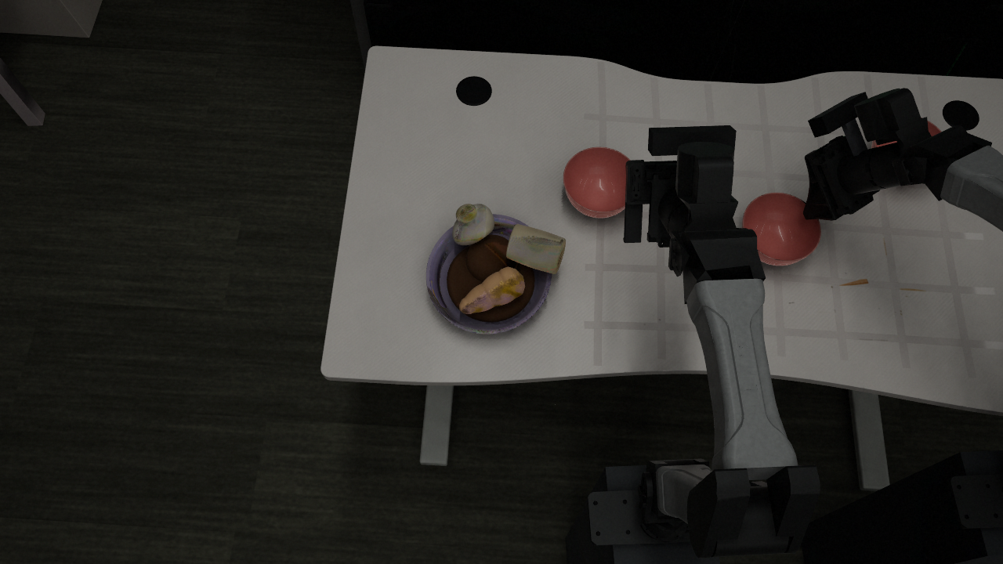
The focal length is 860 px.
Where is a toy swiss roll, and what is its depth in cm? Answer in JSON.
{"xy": [519, 245], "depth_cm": 124.0}
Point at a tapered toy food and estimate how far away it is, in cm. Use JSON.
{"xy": [505, 287], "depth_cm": 122.7}
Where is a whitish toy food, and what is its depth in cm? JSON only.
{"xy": [477, 218], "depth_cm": 126.4}
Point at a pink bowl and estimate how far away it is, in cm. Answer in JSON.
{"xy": [599, 194], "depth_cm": 136.6}
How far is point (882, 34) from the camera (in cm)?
177.7
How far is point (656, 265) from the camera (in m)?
1.319
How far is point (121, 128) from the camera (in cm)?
224.0
